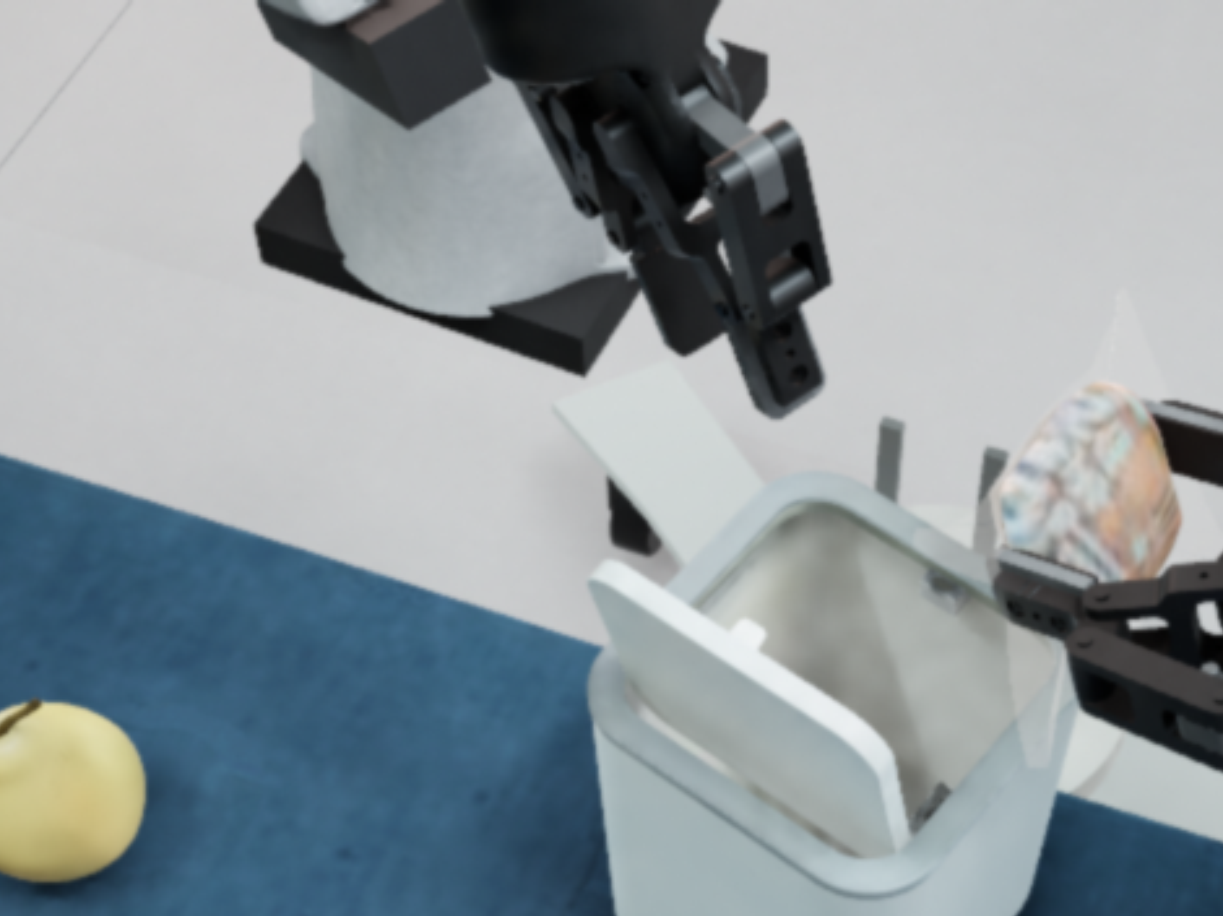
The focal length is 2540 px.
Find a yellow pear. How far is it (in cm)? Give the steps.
Location: (74, 808)
Edges: (28, 879), (63, 705)
Size in the image = sqrt((63 - 28)^2 + (879 - 705)^2) = 177 px
True size: about 6.7 cm
Depth = focal length * true size / size in the image = 2540 * 6.7 / 177 = 96.1 cm
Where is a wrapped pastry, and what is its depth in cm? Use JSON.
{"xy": [1081, 451], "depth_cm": 76.4}
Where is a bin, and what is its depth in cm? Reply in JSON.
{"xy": [860, 893], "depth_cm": 81.2}
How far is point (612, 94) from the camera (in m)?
0.697
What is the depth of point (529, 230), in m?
1.125
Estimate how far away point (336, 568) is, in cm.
109.0
